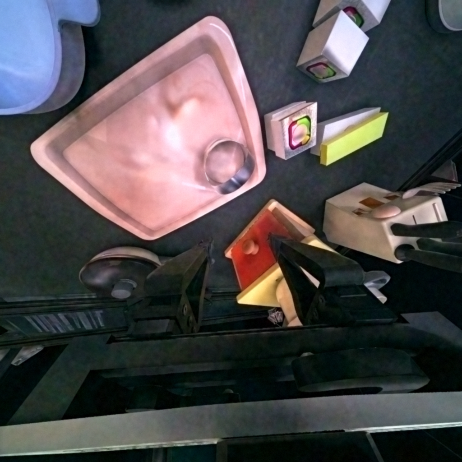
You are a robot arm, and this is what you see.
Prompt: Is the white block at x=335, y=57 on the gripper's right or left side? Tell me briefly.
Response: I'm going with right.

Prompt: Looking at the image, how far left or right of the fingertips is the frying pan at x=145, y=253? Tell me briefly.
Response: It's 14.5 centimeters left.

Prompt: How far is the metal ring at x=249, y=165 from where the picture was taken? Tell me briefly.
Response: Close to 13.0 centimeters.

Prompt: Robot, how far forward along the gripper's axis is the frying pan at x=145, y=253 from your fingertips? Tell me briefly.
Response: Still 5.3 centimeters.

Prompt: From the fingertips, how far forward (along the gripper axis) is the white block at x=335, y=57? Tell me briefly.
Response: About 6.0 centimeters along the axis.

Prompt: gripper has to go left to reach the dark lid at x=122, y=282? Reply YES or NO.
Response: YES

